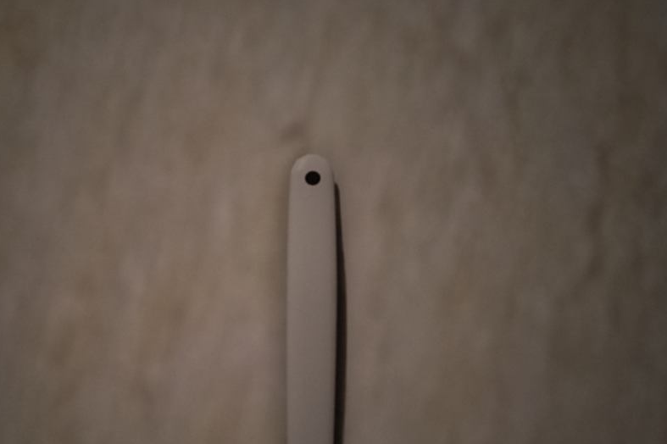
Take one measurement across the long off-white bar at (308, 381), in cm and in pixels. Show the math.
Actual span ≈ 1.3 cm
Edge pixels: (286, 381), (335, 381)
Apparent span = 335 - 286 = 49 px
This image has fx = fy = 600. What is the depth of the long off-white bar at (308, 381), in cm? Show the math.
Depth = focal length × actual span / apparent span = 600 × 1.3 / 49 = 15.9 cm
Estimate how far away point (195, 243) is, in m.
0.169
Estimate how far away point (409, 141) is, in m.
0.169
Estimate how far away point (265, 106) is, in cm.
17.0
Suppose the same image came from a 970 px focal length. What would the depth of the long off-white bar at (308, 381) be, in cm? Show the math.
Depth = focal length × actual span / apparent span = 970 × 1.3 / 49 = 25.7 cm
